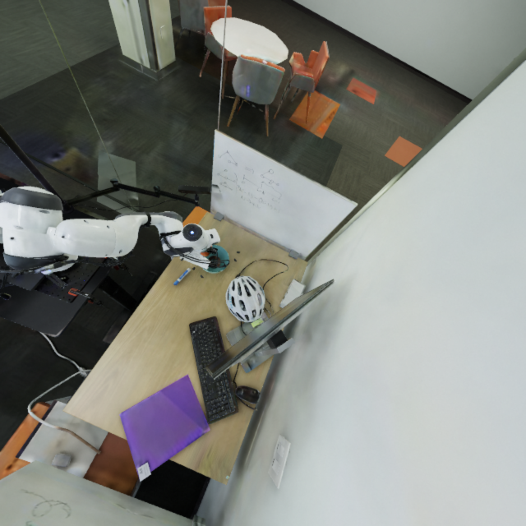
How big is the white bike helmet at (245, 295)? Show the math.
Physical size ≈ 24.0 cm
Opposite edges: (245, 276), (245, 321)
Apparent size = 321 - 276 = 45 px
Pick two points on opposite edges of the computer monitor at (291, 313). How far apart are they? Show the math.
Physical size ≈ 52.1 cm
Opposite edges: (211, 376), (335, 280)
Apparent size = √((335 - 211)² + (376 - 280)²) = 157 px
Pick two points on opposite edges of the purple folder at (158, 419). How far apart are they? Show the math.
Physical size ≈ 25.5 cm
Opposite edges: (146, 397), (178, 452)
Apparent size = √((178 - 146)² + (452 - 397)²) = 64 px
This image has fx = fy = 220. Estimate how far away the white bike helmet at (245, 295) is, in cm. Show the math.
Depth = focal length · physical size / apparent size = 220 · 24.0 / 45 = 117.3 cm
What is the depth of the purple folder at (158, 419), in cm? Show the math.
Depth = focal length · physical size / apparent size = 220 · 25.5 / 64 = 87.7 cm
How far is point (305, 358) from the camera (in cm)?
94.2
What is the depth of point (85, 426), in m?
1.025
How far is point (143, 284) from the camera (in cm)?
182.4
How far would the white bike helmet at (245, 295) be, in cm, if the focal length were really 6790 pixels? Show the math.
Depth = focal length · physical size / apparent size = 6790 · 24.0 / 45 = 3621.3 cm
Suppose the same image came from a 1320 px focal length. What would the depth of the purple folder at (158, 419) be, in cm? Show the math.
Depth = focal length · physical size / apparent size = 1320 · 25.5 / 64 = 525.9 cm
